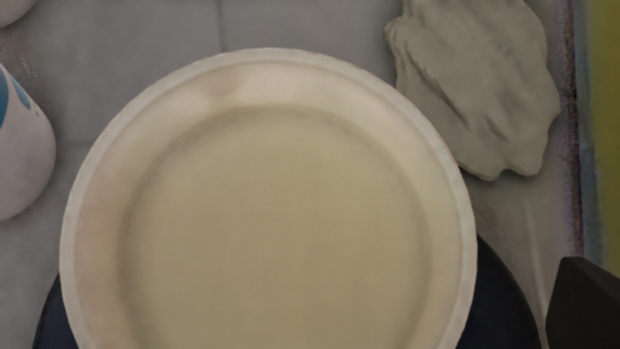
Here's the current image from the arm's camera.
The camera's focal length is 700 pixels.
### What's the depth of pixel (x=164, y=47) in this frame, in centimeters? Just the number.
25.4

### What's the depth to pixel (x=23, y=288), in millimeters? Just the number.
237

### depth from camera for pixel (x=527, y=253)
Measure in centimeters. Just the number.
23.9

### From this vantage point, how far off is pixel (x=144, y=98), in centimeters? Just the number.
12.3

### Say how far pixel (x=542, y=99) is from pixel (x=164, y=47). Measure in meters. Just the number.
0.134

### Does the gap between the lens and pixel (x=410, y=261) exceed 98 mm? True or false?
true

